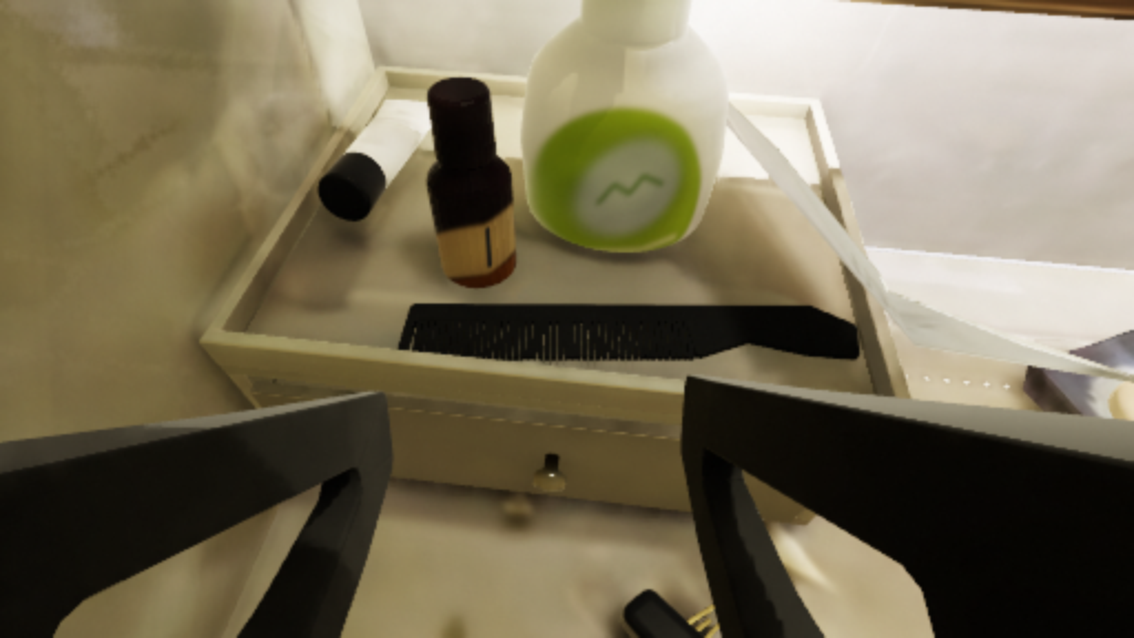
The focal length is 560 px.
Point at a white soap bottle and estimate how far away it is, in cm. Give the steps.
Pixel: (616, 134)
Opposite edges: (521, 126), (725, 126)
Apparent size = 725 - 521 = 204 px
Actual size ≈ 7.9 cm
Distance from the camera = focal length * actual size / apparent size = 560 * 7.9 / 204 = 21.7 cm
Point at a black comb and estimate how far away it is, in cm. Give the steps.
Pixel: (807, 331)
Opposite edges: (401, 332), (857, 332)
Apparent size = 857 - 401 = 456 px
Actual size ≈ 17.9 cm
Distance from the camera = focal length * actual size / apparent size = 560 * 17.9 / 456 = 22.0 cm
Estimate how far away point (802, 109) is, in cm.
31.9
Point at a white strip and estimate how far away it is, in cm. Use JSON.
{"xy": [933, 333], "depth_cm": 17.9}
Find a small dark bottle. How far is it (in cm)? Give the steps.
Pixel: (488, 222)
Opposite edges: (434, 227), (513, 219)
Apparent size = sqrt((513 - 434)^2 + (227 - 219)^2) = 79 px
Actual size ≈ 3.1 cm
Distance from the camera = focal length * actual size / apparent size = 560 * 3.1 / 79 = 22.0 cm
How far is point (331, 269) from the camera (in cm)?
24.3
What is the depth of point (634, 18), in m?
0.183
